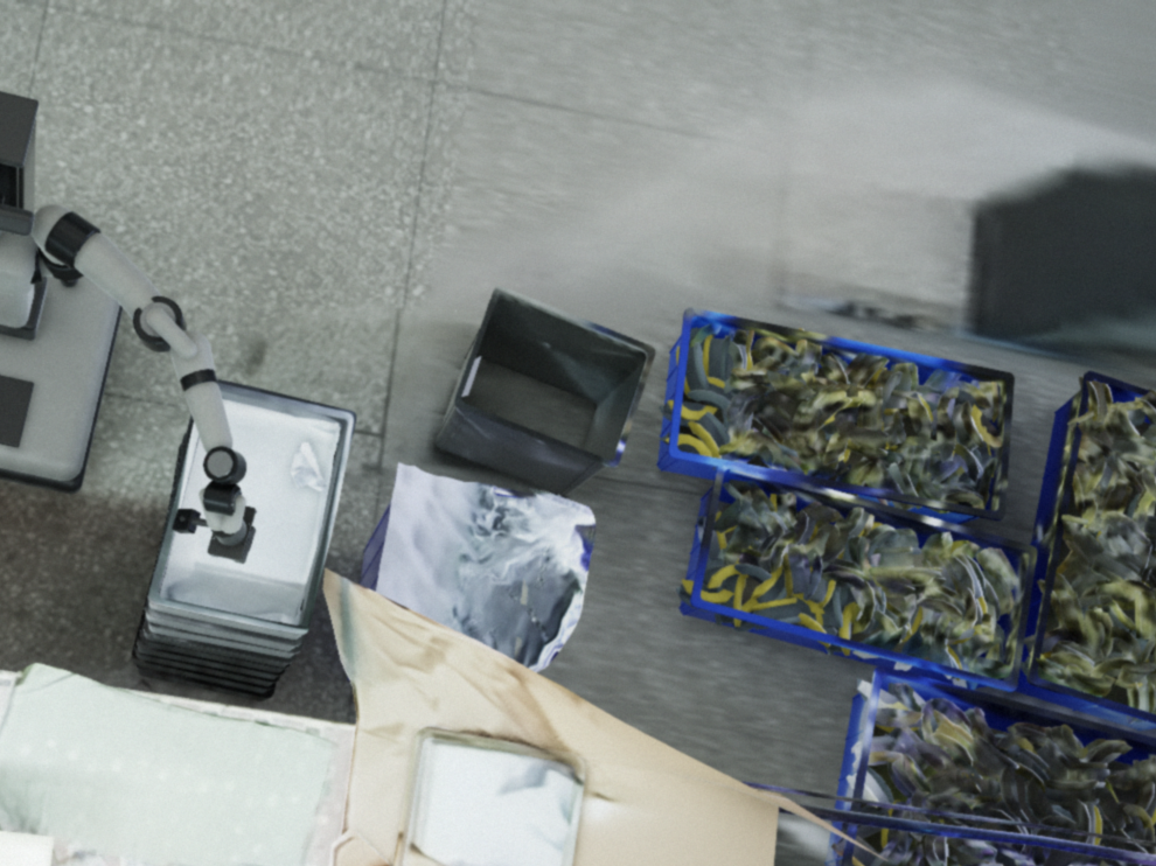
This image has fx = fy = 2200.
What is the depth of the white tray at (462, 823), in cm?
426.2
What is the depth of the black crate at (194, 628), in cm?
413.5
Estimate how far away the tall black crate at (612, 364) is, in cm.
484.2
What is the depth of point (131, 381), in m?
5.024
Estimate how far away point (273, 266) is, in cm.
516.9
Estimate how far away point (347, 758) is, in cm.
418.1
